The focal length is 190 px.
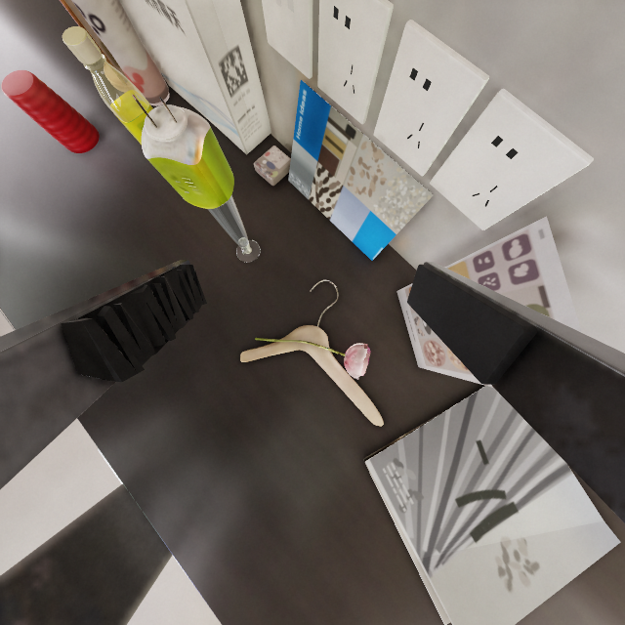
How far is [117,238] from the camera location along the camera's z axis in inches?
14.31

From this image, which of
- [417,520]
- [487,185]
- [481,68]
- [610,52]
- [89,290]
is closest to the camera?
[610,52]

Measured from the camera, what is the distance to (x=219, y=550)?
28.7cm

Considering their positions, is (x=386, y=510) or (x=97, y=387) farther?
(x=386, y=510)

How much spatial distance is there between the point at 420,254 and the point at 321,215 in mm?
198

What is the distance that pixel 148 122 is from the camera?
15.3 cm

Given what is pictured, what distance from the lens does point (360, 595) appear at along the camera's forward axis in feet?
0.91

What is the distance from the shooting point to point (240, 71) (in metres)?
0.29

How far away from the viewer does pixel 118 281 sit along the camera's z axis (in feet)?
1.15

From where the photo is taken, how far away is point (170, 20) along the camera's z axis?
0.25m

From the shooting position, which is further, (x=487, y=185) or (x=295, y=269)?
(x=295, y=269)

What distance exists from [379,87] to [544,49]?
0.13 metres

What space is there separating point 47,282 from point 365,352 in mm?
599

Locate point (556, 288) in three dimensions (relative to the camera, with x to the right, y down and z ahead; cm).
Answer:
(18.3, -1.8, 13.9)

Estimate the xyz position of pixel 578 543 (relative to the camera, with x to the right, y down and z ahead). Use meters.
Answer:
(0.398, 0.346, 0.277)

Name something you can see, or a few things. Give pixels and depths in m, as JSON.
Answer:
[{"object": "small colourful box", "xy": [276, 168], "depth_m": 0.361}, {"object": "pink flower", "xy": [358, 353], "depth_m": 0.283}, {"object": "white container", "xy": [195, 65], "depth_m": 0.285}, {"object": "plug adapter", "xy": [195, 150], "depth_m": 0.160}, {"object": "beige wooden hanger", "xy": [341, 379], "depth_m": 0.316}, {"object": "collage brochure", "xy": [347, 155], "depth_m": 0.274}]

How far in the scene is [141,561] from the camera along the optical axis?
11.01 inches

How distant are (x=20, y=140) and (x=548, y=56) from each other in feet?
2.79
